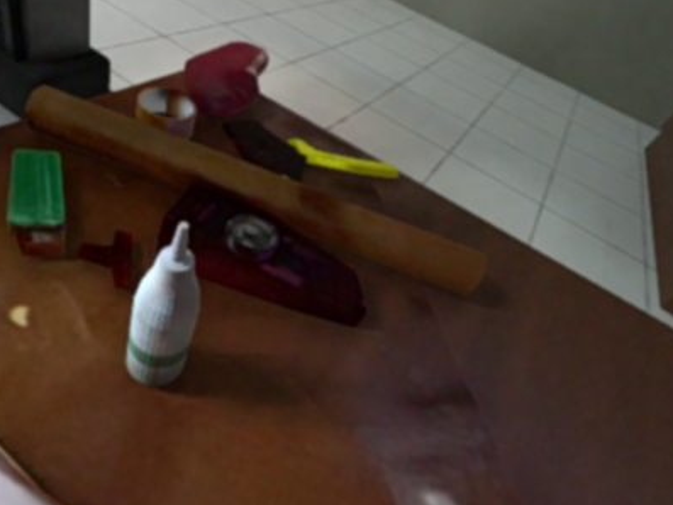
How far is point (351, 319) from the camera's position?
250 millimetres

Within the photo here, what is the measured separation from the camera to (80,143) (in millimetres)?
255

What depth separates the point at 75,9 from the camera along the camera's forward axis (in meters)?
0.546

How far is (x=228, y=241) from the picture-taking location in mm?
238

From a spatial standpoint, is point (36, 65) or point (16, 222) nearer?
point (16, 222)

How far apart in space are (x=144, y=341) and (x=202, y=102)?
22.7 cm

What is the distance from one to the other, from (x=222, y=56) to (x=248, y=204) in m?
0.184

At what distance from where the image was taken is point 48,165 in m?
0.234

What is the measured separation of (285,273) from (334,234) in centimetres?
5.1

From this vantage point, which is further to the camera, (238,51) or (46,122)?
(238,51)

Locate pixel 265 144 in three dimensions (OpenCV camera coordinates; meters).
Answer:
(-0.055, -0.081, 0.335)

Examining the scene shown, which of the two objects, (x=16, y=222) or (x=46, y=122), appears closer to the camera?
(x=16, y=222)

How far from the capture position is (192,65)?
353mm

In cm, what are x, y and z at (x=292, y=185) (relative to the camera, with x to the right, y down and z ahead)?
(-2.9, -4.1, 27.6)

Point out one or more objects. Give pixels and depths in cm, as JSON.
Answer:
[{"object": "long brown bar", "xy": [55, 117], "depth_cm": 24.7}, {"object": "green rectangular block", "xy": [29, 173], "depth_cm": 22.4}, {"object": "white glue bottle", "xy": [168, 299], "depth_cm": 15.0}]

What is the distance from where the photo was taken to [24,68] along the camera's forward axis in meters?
0.522

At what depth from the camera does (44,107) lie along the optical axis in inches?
9.66

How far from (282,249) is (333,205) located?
0.149 ft
